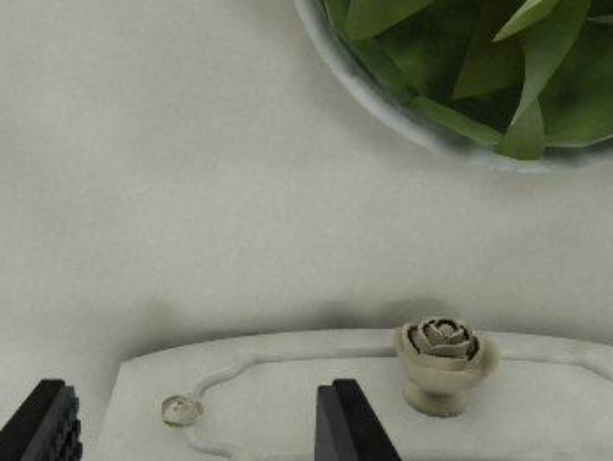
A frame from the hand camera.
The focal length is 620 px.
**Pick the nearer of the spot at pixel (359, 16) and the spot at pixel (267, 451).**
spot at pixel (359, 16)

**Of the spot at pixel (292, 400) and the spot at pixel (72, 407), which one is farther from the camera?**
spot at pixel (292, 400)

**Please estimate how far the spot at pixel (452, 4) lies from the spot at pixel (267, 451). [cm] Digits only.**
10.3

